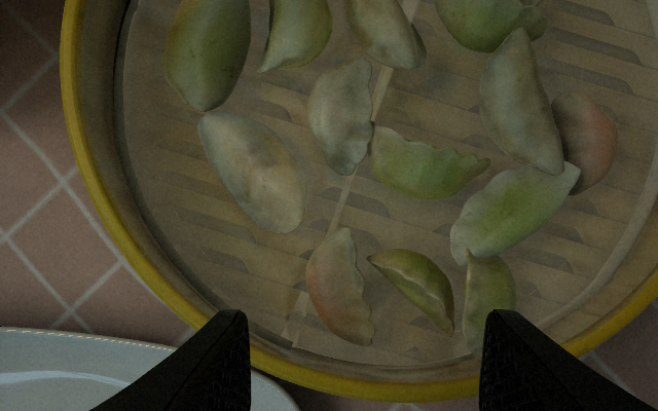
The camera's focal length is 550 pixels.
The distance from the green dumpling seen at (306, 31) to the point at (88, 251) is 14.9 cm.
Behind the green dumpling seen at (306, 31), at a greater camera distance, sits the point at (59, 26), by 5.8 cm.
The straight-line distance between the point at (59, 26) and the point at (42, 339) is 15.1 cm.
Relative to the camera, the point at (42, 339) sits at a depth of 24.9 cm.
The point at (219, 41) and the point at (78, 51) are 5.2 cm apart.
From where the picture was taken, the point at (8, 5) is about 27.6 cm away.
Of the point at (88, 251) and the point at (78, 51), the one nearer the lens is the point at (78, 51).
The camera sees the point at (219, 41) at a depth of 21.9 cm.
